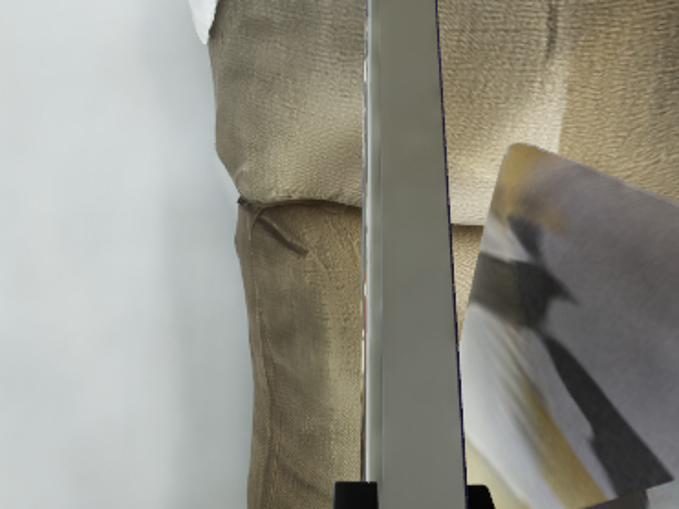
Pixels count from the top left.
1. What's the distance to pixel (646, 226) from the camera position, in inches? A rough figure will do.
10in.
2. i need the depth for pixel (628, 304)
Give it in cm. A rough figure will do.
25cm.
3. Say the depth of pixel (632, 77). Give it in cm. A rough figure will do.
47cm.
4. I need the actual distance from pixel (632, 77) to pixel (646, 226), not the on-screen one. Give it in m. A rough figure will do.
0.24m.
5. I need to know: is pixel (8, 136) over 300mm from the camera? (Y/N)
Y.
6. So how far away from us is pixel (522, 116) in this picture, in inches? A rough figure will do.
20in.
